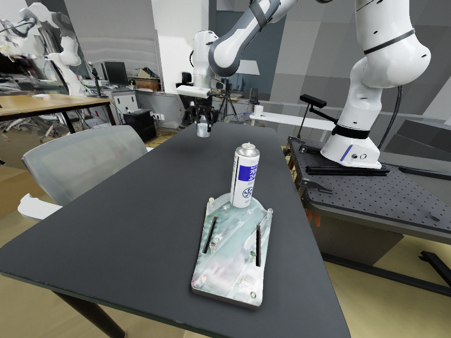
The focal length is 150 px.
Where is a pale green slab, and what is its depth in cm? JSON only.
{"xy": [236, 269], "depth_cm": 28.7}
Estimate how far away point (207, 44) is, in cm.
51.4
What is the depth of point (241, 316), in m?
0.245
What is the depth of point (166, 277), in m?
0.285
